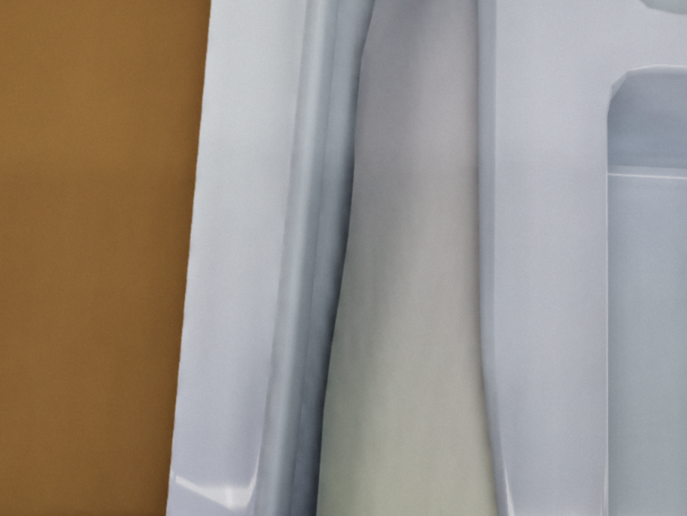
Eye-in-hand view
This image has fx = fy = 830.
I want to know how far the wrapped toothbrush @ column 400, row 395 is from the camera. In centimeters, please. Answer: Estimated at 10.2 centimeters.
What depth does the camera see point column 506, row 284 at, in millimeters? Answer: About 97 millimeters.
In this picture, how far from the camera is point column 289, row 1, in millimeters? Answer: Its depth is about 104 millimeters.
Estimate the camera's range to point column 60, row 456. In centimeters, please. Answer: About 12.8 centimeters from the camera.
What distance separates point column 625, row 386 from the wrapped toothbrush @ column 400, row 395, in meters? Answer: 0.044 meters
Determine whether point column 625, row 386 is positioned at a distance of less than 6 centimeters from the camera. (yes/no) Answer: No
